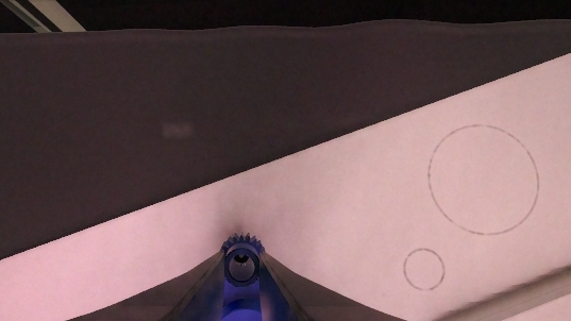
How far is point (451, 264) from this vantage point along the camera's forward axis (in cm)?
14.9

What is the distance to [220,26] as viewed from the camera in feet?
2.374

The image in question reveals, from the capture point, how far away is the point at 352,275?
137 mm

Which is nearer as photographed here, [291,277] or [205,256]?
[291,277]

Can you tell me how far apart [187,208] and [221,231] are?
2.3cm

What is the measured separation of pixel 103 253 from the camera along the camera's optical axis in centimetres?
11.2

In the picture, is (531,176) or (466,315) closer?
(466,315)

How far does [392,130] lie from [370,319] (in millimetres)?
132

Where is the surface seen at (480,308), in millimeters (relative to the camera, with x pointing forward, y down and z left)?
(145, 80, -98)

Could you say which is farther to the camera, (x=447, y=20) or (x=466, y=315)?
(x=447, y=20)

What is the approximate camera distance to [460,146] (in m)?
0.159

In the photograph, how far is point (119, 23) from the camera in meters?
0.572

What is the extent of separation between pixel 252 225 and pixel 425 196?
99mm

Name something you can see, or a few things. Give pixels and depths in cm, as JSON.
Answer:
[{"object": "small blue gear", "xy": [253, 246], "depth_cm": 10.4}]

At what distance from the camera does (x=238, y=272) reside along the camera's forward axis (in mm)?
101

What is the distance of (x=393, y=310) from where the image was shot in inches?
5.48

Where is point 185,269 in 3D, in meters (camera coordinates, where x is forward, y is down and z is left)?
(0.120, 0.060, 0.057)

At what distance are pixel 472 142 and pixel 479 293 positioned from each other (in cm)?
8.3
